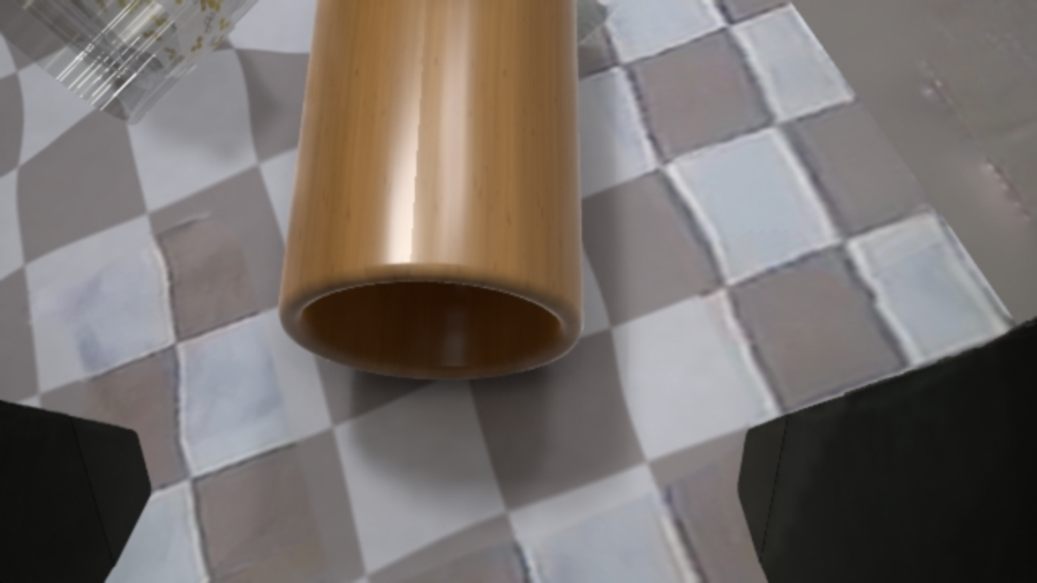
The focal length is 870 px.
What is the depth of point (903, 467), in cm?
7.8
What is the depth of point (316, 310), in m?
0.215
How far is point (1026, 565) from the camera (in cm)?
6.1
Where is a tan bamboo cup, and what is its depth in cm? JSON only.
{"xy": [436, 238], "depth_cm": 17.6}
